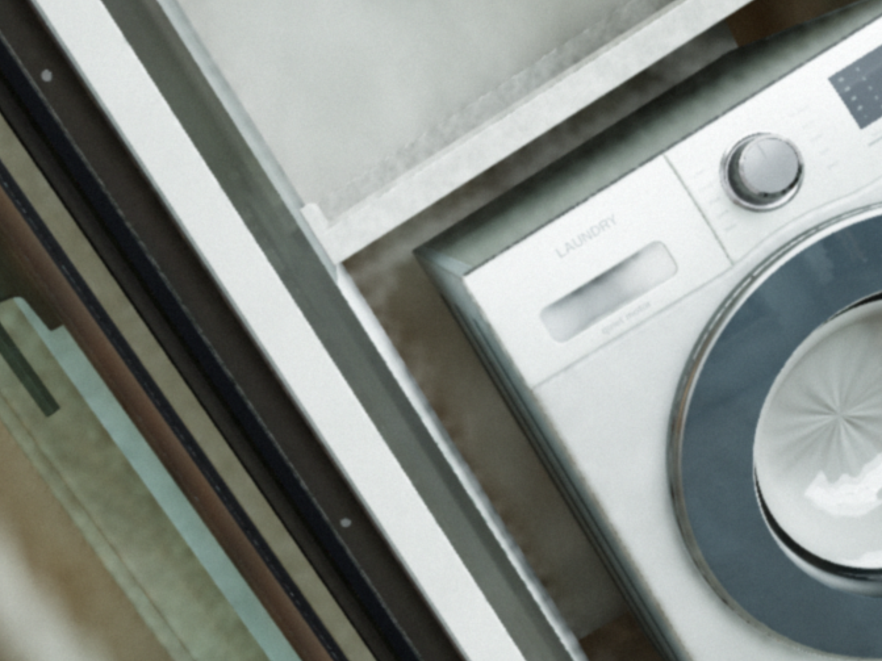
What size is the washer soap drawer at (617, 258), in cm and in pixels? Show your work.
True span ~ 23.3 cm
Endpoints: (492, 335), (697, 210)
Span in pixels = sqrt((697 - 492)**2 + (335 - 210)**2) = 240 px
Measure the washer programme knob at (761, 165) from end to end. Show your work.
True span ~ 6.5 cm
Endpoints: (741, 144), (789, 193)
Span in pixels = sqrt((789 - 741)**2 + (193 - 144)**2) = 69 px
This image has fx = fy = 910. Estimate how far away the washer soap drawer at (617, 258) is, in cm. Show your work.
Depth = focal length * true span / span in pixels = 910 * 23.3 / 240 = 88.3 cm
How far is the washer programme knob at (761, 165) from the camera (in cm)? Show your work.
Depth = focal length * true span / span in pixels = 910 * 6.5 / 69 = 85.7 cm
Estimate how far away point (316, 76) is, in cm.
154.9
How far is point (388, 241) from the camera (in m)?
1.614
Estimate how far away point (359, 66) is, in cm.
154.8
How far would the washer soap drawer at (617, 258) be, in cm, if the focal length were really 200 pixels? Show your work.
Depth = focal length * true span / span in pixels = 200 * 23.3 / 240 = 19.4 cm
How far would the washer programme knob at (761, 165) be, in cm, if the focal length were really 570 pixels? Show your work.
Depth = focal length * true span / span in pixels = 570 * 6.5 / 69 = 53.7 cm
